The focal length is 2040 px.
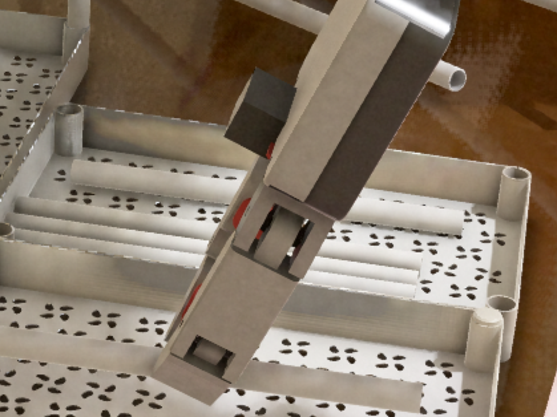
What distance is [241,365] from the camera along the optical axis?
99.7 cm

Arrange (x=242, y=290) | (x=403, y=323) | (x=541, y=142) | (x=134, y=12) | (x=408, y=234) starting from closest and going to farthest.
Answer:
(x=242, y=290), (x=403, y=323), (x=408, y=234), (x=541, y=142), (x=134, y=12)

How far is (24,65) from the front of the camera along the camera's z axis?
1509mm

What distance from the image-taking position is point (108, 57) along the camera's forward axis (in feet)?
5.065

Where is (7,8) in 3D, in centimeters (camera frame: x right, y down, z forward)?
(-21.2, -15.7, 160.9)

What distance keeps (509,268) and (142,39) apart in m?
0.412

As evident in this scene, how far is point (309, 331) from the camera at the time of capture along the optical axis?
1213mm

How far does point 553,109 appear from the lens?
1529mm

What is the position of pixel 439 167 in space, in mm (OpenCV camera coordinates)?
(108, -27, 1367)

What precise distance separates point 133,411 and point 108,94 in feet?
1.349

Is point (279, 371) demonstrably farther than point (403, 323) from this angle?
No

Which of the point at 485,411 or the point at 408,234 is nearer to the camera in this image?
the point at 485,411

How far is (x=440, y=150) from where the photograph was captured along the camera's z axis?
1452mm

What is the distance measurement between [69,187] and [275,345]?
0.224 meters

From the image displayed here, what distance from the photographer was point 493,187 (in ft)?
4.487

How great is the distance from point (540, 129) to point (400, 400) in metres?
0.488

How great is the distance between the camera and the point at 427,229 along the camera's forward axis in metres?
1.330

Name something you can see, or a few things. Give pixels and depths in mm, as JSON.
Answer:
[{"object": "white rod", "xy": [81, 356], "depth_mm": 1067}]
